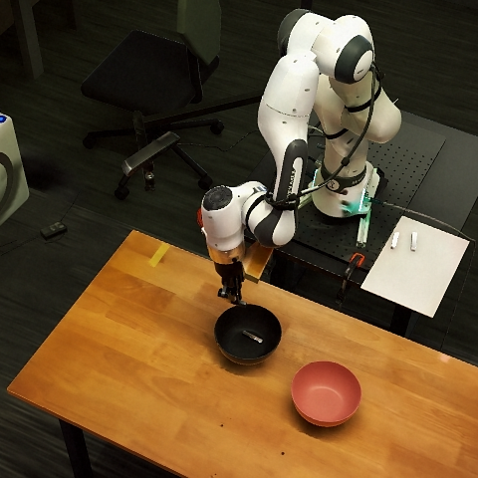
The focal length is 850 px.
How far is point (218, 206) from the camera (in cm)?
187.4
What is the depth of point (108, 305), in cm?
227.9
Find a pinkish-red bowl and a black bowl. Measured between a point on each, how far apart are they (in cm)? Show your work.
Pinkish-red bowl: at (313, 385), depth ≈ 211.2 cm
Black bowl: at (238, 320), depth ≈ 222.4 cm
Gap in the image plane ≈ 23.9 cm
Depth gap = 222.4 - 211.2 = 11.2 cm
Total distance = sqrt(gap in the image plane^2 + depth gap^2) = sqrt(23.9^2 + 11.2^2) = 26.4 cm
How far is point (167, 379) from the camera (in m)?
2.127
